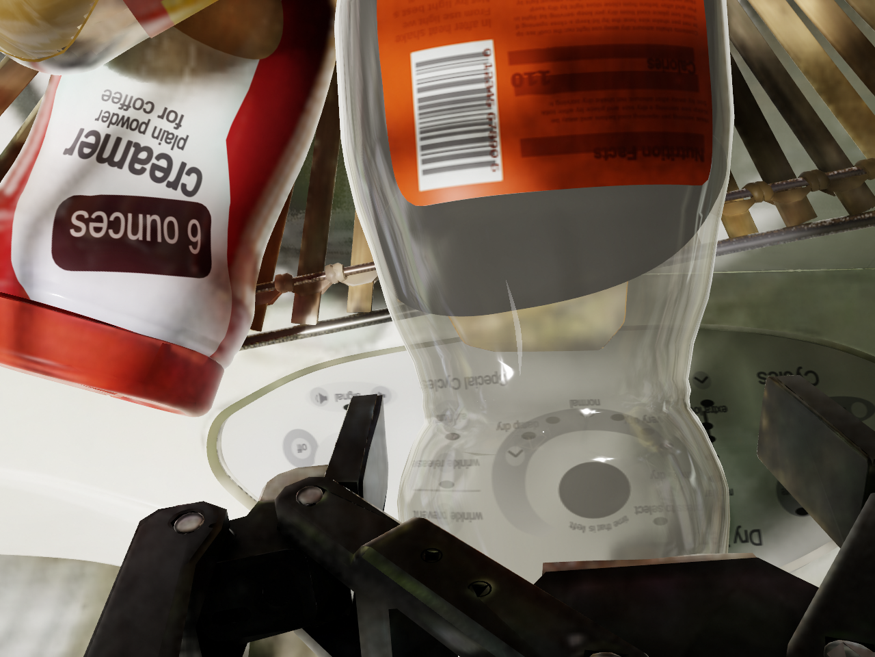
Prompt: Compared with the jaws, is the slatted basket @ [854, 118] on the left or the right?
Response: right

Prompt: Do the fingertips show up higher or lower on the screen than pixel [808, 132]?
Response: lower

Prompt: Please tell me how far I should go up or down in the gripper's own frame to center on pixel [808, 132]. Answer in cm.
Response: up 5.9 cm

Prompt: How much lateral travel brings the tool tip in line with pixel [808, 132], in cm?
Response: right 7.9 cm

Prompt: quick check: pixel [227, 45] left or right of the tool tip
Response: left

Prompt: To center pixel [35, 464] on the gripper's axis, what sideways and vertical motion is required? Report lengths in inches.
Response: left 8.3 in and down 3.5 in

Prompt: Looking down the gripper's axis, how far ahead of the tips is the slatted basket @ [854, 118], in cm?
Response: about 5.6 cm

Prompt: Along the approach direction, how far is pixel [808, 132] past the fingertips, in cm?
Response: about 5.6 cm

